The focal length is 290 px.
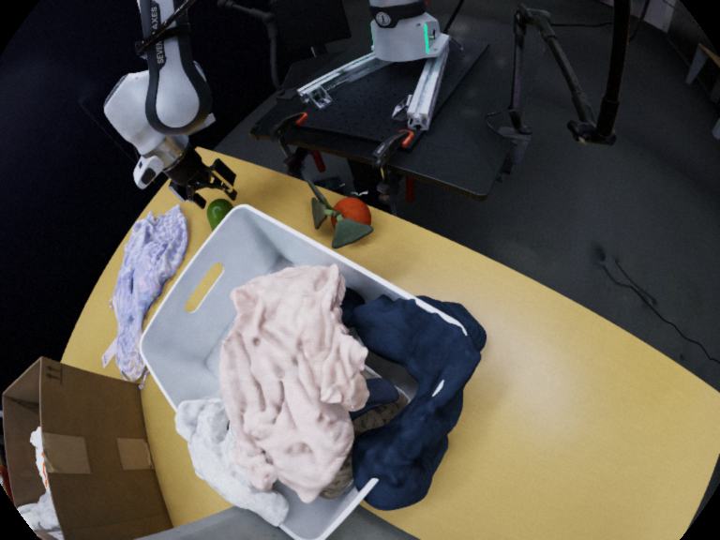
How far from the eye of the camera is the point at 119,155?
1.478 metres

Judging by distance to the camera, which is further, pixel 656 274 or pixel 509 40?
pixel 656 274

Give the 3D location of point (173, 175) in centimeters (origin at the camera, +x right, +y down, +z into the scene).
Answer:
(-34.7, -17.6, 44.1)

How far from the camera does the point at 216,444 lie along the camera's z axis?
0.256 metres

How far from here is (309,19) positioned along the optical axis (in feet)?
4.222

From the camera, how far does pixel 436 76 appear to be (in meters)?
0.509

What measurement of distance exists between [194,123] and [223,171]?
0.574ft

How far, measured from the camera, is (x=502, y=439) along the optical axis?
33.4 centimetres

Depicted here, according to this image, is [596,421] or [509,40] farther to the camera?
[509,40]

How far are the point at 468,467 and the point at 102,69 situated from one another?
2.582 metres

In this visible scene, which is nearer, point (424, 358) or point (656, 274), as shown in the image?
point (424, 358)

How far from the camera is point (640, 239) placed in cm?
105.0

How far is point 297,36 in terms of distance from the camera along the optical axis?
1392mm

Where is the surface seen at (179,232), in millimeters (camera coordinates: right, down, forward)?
(-460, -94, 633)

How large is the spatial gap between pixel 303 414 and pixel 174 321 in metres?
0.304

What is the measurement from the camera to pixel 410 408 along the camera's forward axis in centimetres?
25.8

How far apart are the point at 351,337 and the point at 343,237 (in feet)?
0.670
